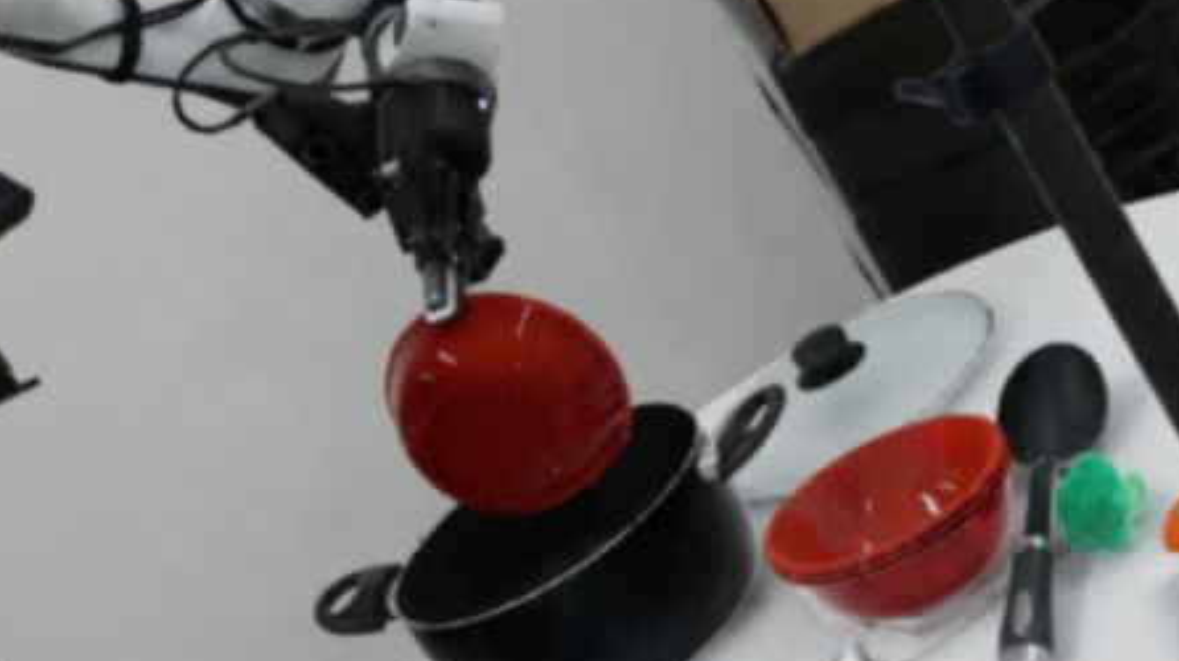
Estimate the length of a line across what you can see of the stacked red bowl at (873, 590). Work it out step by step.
Actual size ≈ 12.9 cm
Opposite edges: (823, 608), (1012, 504)
Size in the image = sqrt((1012 - 823)^2 + (608 - 504)^2) = 216 px
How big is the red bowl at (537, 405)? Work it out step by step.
Actual size ≈ 14.8 cm
Opposite edges: (401, 447), (613, 354)
Size in the image = sqrt((613 - 401)^2 + (447 - 354)^2) = 232 px
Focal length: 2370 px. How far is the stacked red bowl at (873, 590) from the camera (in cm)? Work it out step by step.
Depth = focal length * actual size / size in the image = 2370 * 12.9 / 216 = 141.5 cm
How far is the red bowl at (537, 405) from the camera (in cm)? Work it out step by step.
Depth = focal length * actual size / size in the image = 2370 * 14.8 / 232 = 151.2 cm
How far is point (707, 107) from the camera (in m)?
2.667
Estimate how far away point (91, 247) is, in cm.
266.5
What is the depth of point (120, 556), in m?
2.773
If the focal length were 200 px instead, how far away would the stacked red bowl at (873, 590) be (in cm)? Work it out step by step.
Depth = focal length * actual size / size in the image = 200 * 12.9 / 216 = 11.9 cm
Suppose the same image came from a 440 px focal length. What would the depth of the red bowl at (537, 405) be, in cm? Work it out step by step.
Depth = focal length * actual size / size in the image = 440 * 14.8 / 232 = 28.1 cm
